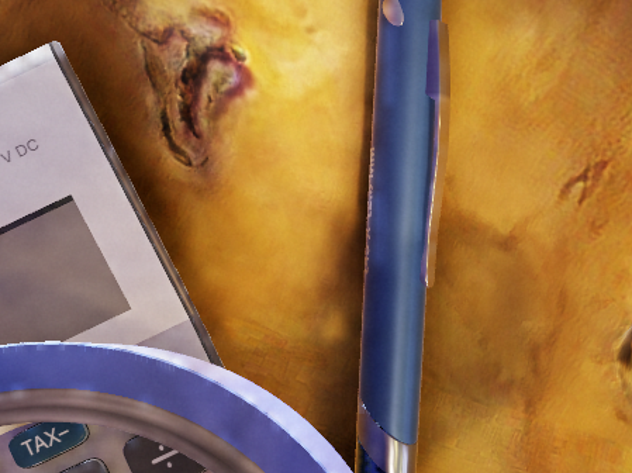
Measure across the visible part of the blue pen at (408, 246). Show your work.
Real span ≈ 1.3 cm
Edges: (366, 244), (436, 248)
Span in the image = √((436 − 366)² + (248 − 244)²) = 70 px
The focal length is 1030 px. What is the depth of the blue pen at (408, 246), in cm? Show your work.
Distance from the camera = focal length × real span / span in the image = 1030 × 1.3 / 70 = 19.1 cm
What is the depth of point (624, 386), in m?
0.184
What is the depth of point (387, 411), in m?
0.185
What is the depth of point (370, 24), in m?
0.193
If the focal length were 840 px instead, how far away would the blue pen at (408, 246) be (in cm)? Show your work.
Distance from the camera = focal length × real span / span in the image = 840 × 1.3 / 70 = 15.6 cm
